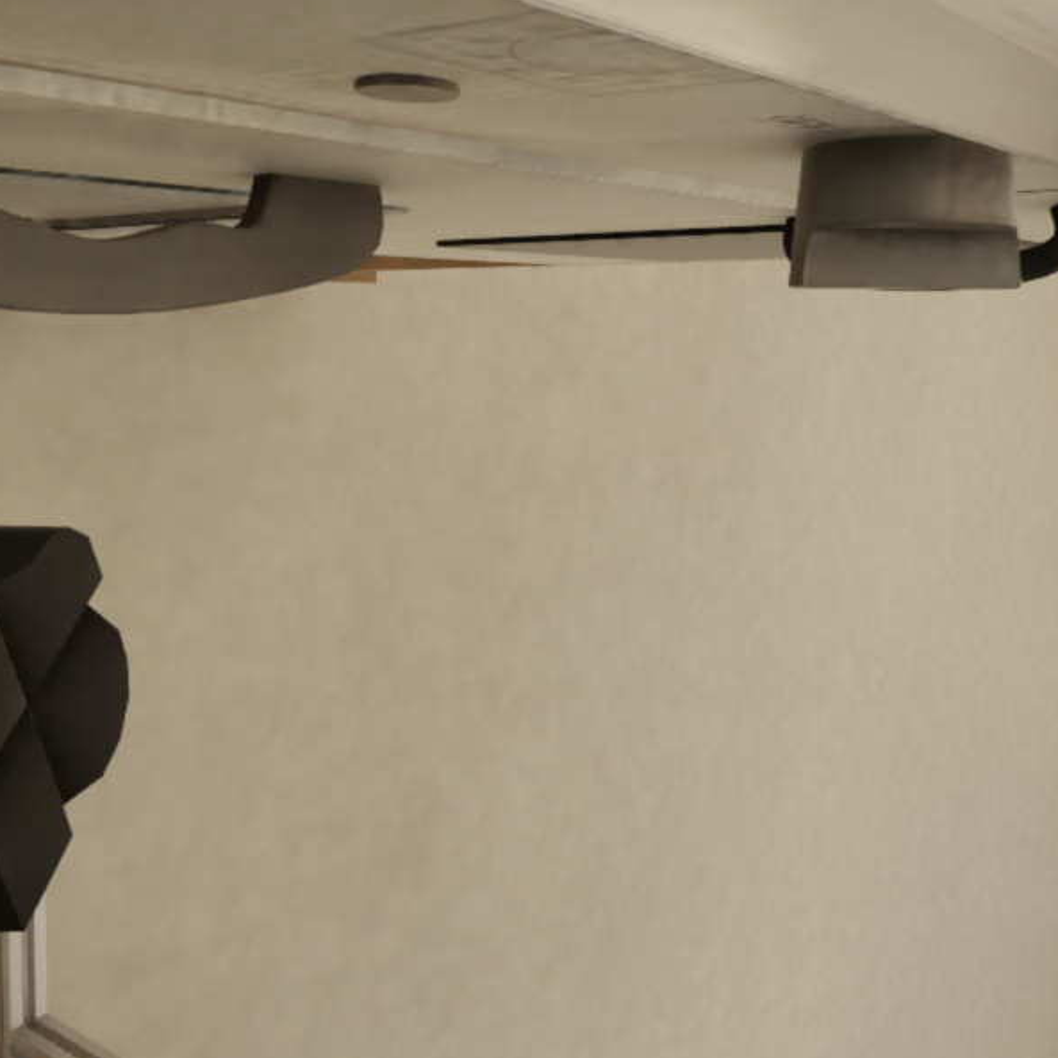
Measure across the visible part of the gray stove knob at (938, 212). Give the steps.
Actual size ≈ 3.8 cm
Edges: (795, 212), (1016, 212)
Size in pixels = 1016 - 795 = 221 px
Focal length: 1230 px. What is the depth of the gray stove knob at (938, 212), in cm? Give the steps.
Distance = focal length · actual size / size in pixels = 1230 · 3.8 / 221 = 21.1 cm
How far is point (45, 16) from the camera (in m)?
0.124
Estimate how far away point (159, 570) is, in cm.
78.3
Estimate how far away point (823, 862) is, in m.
1.552
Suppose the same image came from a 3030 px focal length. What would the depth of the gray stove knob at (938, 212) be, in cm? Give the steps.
Distance = focal length · actual size / size in pixels = 3030 · 3.8 / 221 = 52.1 cm
